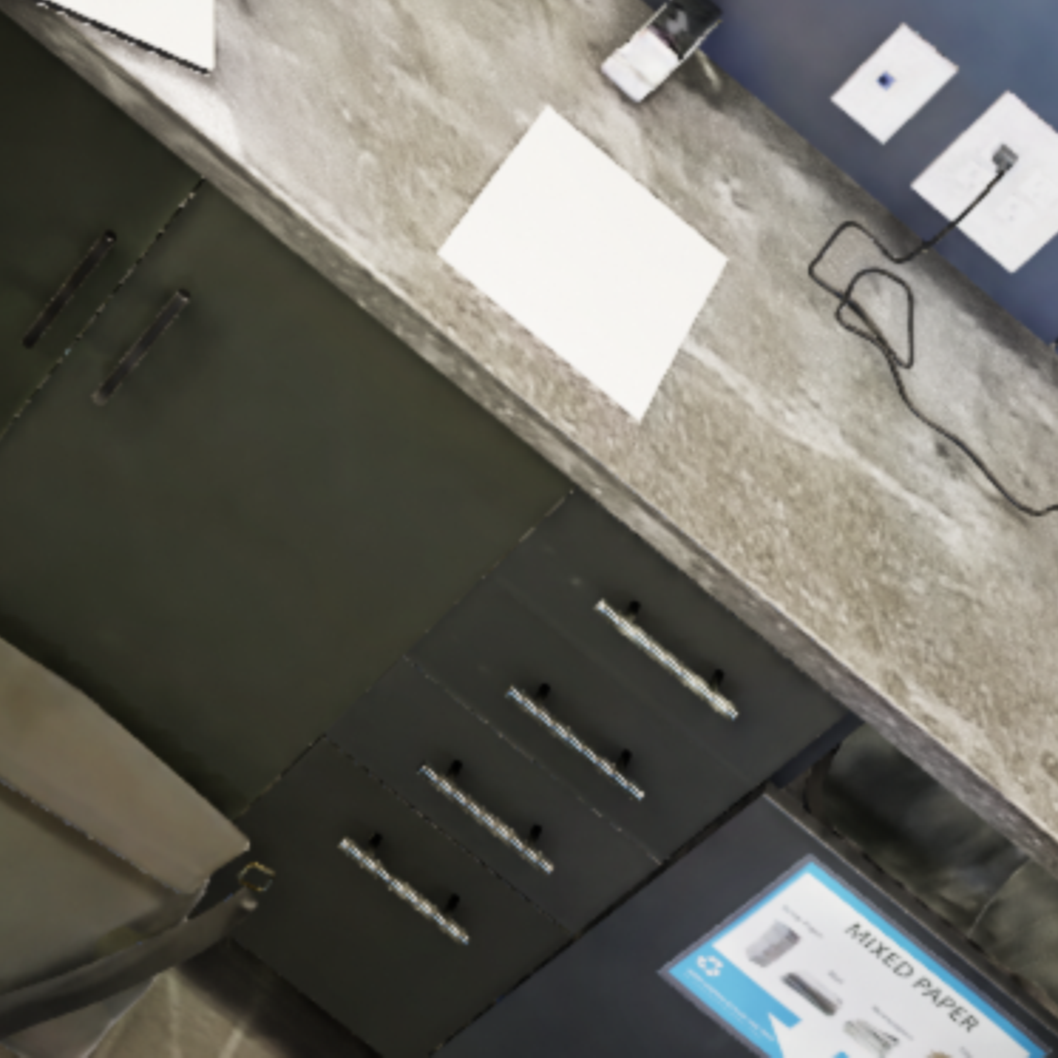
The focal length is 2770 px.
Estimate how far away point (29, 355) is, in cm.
244.2
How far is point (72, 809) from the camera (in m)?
2.569
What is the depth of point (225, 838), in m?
2.596
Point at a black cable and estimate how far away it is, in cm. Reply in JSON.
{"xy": [849, 302], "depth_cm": 264.6}
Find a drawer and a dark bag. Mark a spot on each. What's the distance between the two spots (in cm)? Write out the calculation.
Drawer: at (514, 679), depth ≈ 246.5 cm
Dark bag: at (89, 858), depth ≈ 258.8 cm
Offset in the image plane ≈ 44.0 cm
Depth offset = 258.8 − 246.5 = 12.3 cm
Distance = √(offset in the image plane² + depth offset²) = √(44.0² + 12.3²) = 45.7 cm
